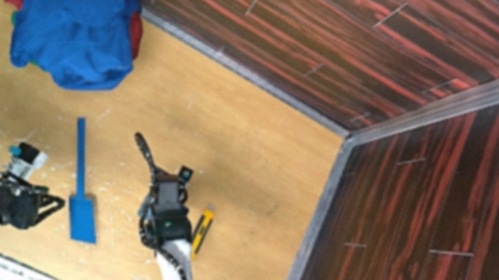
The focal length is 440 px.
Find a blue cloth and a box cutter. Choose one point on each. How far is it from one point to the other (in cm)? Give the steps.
Blue cloth: at (96, 18), depth ≈ 105.9 cm
Box cutter: at (195, 242), depth ≈ 115.3 cm
Difference across the image ≈ 60.8 cm
Depth difference = 115.3 - 105.9 = 9.4 cm
Distance = sqrt(difference across the image^2 + depth difference^2) = sqrt(60.8^2 + 9.4^2) = 61.5 cm
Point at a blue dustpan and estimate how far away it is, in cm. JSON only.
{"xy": [76, 215], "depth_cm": 107.5}
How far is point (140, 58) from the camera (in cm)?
120.9
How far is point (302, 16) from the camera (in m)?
0.955
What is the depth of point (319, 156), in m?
1.344
